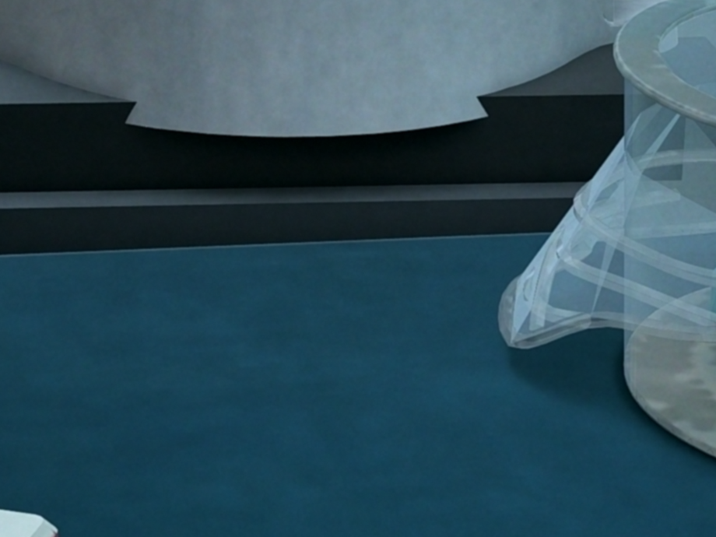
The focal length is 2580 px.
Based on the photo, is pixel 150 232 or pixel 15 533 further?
pixel 150 232

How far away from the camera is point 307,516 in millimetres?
422

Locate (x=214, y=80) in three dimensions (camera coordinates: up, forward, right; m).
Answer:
(0.040, 0.556, -0.031)

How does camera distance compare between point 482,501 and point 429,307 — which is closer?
point 482,501

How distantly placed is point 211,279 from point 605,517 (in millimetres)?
123

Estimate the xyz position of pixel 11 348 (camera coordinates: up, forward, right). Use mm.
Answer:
(-15, 484, -65)

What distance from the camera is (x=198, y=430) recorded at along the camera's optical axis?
451 mm

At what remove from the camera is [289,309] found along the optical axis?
50.3cm

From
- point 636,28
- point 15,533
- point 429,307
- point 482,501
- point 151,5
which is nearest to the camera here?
point 15,533

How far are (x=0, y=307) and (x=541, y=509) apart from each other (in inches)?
5.10

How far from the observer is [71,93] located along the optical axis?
0.57 meters

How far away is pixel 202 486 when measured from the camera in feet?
1.42

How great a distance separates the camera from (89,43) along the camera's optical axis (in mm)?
568

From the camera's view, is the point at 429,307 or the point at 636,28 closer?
the point at 636,28

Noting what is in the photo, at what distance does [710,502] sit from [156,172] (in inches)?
7.24

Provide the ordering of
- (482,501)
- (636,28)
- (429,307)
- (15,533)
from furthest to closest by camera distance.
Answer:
(429,307) → (636,28) → (482,501) → (15,533)

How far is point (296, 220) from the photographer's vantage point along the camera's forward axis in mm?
565

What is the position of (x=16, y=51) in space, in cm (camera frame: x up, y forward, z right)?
(4.9, 58.5, -7.7)

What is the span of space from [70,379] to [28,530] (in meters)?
0.25

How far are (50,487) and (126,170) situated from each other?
0.15 m

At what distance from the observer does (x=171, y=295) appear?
1.669ft

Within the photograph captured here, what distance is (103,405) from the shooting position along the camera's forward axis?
1.511 ft
